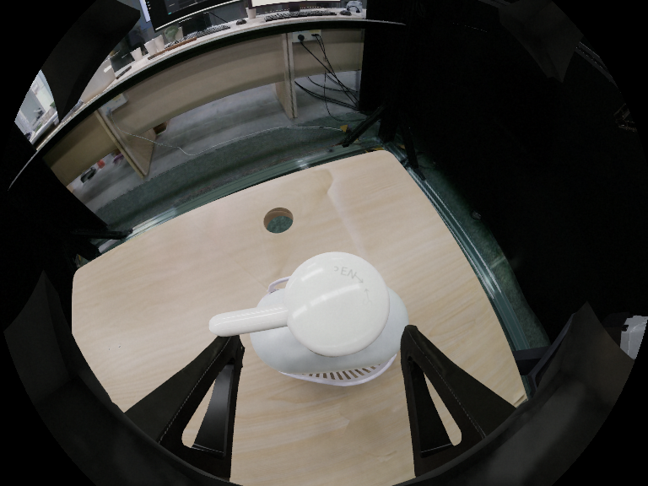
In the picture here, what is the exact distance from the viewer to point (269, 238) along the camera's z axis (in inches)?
13.77

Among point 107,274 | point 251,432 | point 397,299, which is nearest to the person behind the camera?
point 397,299

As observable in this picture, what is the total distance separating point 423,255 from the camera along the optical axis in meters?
0.336

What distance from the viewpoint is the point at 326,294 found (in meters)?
0.060

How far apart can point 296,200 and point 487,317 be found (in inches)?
14.67

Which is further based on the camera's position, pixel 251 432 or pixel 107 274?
pixel 107 274

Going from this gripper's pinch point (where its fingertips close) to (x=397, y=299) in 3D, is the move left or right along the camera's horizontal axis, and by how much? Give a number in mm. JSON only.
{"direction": "right", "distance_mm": 47}

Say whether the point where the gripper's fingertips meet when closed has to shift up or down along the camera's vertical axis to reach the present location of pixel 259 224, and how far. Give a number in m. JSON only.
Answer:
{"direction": "up", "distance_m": 0.074}

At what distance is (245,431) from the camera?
0.221 metres

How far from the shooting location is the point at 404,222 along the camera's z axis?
1.191 feet

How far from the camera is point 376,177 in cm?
40.6

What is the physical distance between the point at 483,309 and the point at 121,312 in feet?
2.025

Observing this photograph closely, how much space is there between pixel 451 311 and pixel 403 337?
0.258m

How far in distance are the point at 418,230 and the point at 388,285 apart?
0.111m

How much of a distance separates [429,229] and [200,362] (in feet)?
1.222

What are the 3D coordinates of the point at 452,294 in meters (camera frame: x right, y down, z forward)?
(0.197, 0.078, 0.307)

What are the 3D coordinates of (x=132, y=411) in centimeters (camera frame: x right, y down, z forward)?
(-5.5, 4.8, 3.6)

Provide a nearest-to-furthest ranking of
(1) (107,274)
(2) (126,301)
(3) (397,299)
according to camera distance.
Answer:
(3) (397,299)
(2) (126,301)
(1) (107,274)

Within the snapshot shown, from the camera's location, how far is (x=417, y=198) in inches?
15.18

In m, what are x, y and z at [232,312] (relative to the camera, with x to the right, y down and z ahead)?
(-0.027, 0.020, 0.061)

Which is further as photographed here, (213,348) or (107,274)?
(107,274)

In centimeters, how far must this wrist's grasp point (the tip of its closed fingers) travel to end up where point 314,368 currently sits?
3.1

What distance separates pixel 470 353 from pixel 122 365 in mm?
562

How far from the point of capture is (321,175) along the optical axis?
40.7 cm

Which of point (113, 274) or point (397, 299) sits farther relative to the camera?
point (113, 274)

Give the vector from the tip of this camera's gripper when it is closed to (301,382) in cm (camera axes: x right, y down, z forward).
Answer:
(-2.7, 13.6, 15.9)

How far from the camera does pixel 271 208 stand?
0.375m
